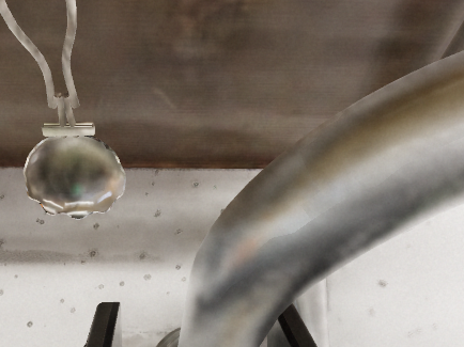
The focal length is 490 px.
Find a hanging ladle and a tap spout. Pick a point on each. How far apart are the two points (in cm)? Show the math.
Hanging ladle: at (70, 162), depth ≈ 19.1 cm
Tap spout: at (419, 135), depth ≈ 5.7 cm
Gap in the image plane ≈ 6.7 cm
Depth gap = 19.1 − 5.7 = 13.4 cm
Straight-line distance = √(gap in the image plane² + depth gap²) = √(6.7² + 13.4²) = 15.0 cm
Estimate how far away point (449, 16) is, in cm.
20.4
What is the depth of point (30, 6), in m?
0.202
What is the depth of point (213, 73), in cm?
23.2
